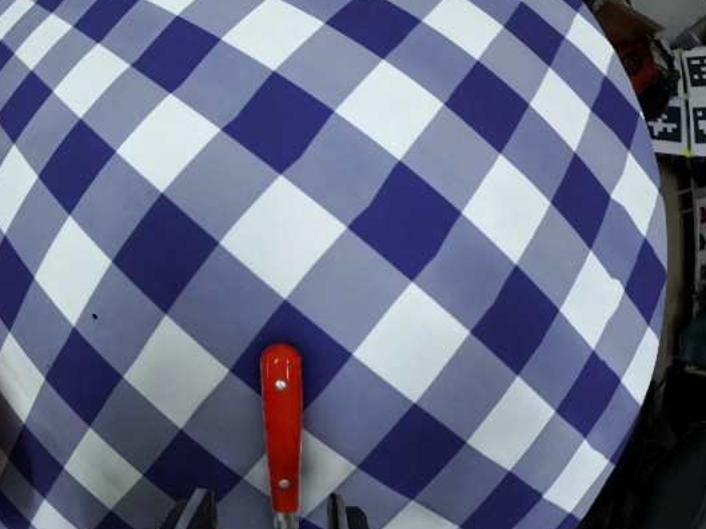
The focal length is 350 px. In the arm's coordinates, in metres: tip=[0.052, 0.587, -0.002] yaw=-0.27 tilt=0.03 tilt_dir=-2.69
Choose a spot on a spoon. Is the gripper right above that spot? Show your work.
Spoon: at (282, 389)
Going straight down, the gripper lands at: (277, 482)
Gap right in the picture: about 0.003 m
Gap up in the picture: about 0.049 m
Picture right, in the arm's axes = (cos(yaw), sin(yaw)) = (cos(-0.27), sin(-0.27)) = (0.964, -0.267)
Picture up, in the arm's axes = (-sin(yaw), cos(yaw)) = (0.267, 0.964)
Move = gap right * picture right + gap up * picture up = 0.003 * (0.964, -0.267) + 0.049 * (0.267, 0.964) = (0.016, 0.046) m
Goal = tip + move = (0.052, 0.587) + (0.016, 0.046) = (0.068, 0.633) m
Length of the move = sqrt(0.016^2 + 0.046^2) = 0.049 m
Lined up (within 0.02 m)? 0.049 >= 0.02, so no
